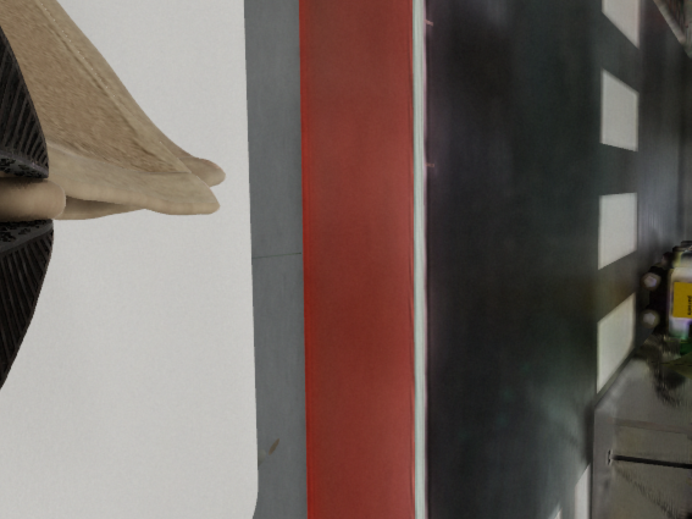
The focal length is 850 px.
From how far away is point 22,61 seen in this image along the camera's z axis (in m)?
0.262

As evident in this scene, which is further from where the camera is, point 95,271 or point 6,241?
point 95,271

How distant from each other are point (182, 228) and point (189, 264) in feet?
0.073

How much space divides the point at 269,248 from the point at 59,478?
1706 millimetres

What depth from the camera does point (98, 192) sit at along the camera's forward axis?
221 millimetres

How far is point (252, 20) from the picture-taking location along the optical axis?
201.8 cm

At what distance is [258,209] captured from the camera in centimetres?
206.2

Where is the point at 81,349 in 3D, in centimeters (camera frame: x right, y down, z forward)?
(-13.4, 4.6, 42.5)

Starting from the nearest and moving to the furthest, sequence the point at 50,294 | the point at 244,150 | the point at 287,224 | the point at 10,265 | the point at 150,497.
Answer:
the point at 10,265
the point at 50,294
the point at 150,497
the point at 244,150
the point at 287,224

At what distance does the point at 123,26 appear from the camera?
0.447 meters

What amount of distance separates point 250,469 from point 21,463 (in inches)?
8.03

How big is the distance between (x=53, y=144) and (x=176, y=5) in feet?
0.943

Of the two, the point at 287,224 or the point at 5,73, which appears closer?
the point at 5,73

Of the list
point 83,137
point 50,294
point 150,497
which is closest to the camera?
point 83,137

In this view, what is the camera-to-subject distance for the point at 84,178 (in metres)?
0.217

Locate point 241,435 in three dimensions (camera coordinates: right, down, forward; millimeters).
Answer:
(-69, 116, 558)

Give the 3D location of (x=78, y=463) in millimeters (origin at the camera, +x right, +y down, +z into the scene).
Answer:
(-135, 103, 425)

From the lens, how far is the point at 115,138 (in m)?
0.269

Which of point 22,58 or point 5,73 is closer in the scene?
point 5,73

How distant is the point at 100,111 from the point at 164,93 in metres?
0.210

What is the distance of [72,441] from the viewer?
42.1 cm

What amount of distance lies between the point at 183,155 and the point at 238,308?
26.1 cm

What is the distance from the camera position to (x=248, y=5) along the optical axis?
6.568 feet
